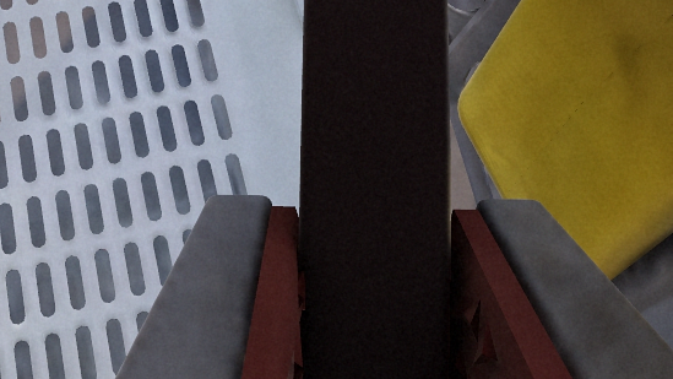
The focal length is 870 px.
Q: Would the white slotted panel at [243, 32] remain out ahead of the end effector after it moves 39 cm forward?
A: Nope
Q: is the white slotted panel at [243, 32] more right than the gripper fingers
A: Nope
